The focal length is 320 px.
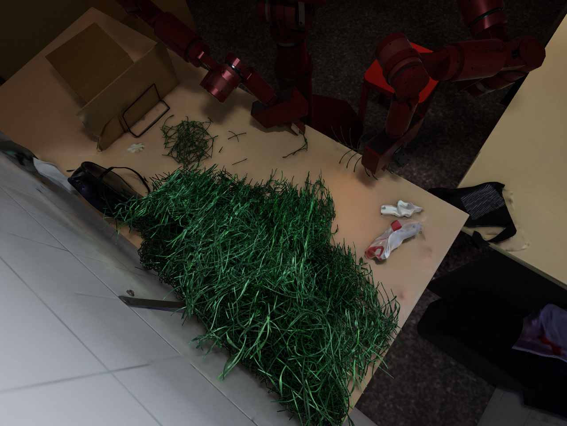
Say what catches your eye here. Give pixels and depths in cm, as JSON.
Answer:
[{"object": "brown cardboard", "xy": [155, 70], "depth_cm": 98.1}, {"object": "black bag", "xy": [485, 198], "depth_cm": 87.1}]

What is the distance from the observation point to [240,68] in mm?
734

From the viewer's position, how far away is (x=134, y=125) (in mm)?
1075

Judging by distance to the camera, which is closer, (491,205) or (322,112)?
(491,205)

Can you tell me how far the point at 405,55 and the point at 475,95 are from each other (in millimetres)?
323

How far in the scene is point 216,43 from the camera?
7.413 ft

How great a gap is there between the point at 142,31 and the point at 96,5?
0.282 metres

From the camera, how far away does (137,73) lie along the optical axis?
0.928m

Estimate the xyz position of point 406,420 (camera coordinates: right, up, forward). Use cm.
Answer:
(52.5, -87.9, 135.9)

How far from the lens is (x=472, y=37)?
690 millimetres

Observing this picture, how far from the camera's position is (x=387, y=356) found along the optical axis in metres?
1.451

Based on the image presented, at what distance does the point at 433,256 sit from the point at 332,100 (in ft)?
3.666

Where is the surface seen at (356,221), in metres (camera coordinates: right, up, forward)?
(0.199, -0.022, 0.871)

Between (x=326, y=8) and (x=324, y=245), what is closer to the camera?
(x=324, y=245)

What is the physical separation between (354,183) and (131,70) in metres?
0.707

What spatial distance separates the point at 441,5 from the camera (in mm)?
2147

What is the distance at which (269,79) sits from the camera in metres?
2.091

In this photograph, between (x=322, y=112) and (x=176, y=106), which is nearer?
(x=176, y=106)
